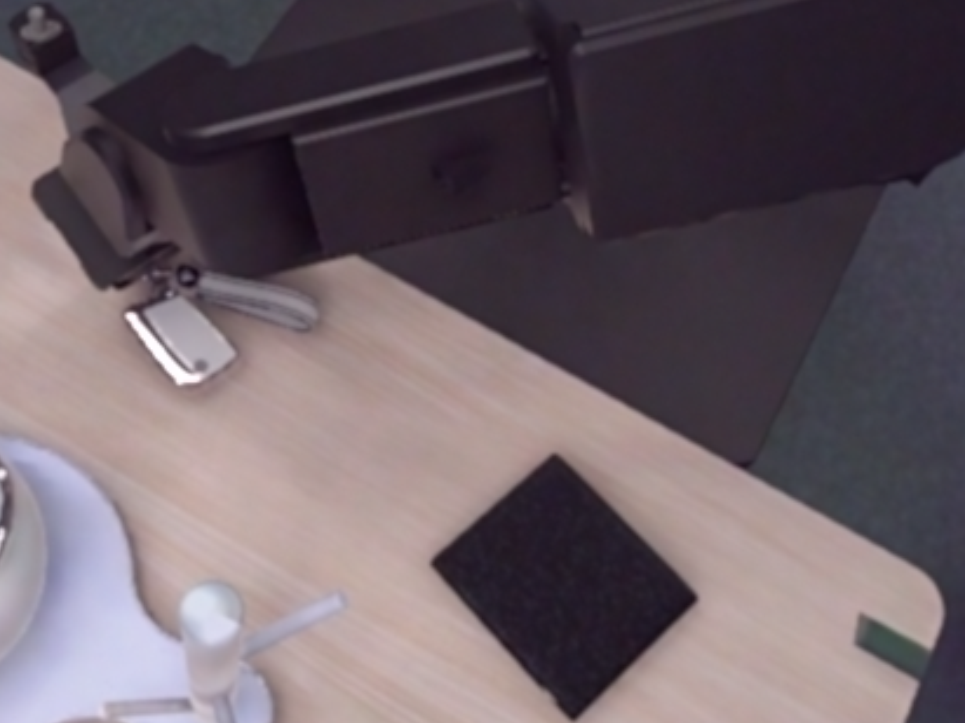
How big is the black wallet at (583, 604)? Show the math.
True size ≈ 11.2 cm
Endpoints: (491, 507), (637, 661)
Size in pixels = √((637 − 491)² + (661 − 507)²) = 212 px
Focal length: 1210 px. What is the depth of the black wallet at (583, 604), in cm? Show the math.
Distance = focal length × true size / size in pixels = 1210 × 11.2 / 212 = 63.9 cm
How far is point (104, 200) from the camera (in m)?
0.552
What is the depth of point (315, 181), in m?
0.478
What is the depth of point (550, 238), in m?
1.142
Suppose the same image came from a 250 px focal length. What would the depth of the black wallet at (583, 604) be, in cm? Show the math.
Distance = focal length × true size / size in pixels = 250 × 11.2 / 212 = 13.2 cm
